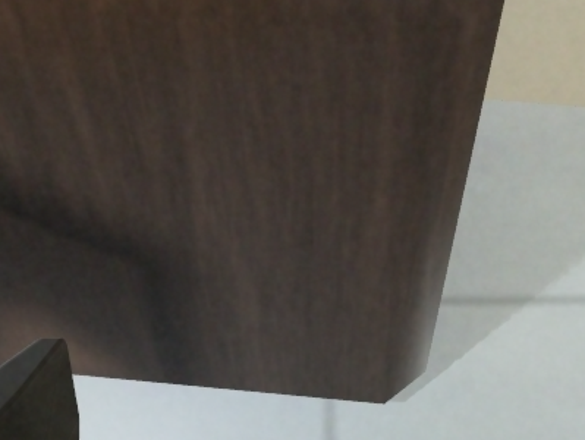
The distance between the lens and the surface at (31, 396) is 0.102 m.
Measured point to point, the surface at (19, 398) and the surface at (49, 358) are 0.011 m apart.
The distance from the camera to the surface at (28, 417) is 0.101 m.
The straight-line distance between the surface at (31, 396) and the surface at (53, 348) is 0.010 m.
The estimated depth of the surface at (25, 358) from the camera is 0.107 m.
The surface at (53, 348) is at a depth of 0.111 m.
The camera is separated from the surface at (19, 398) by 0.098 m.
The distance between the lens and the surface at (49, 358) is 0.108 m.
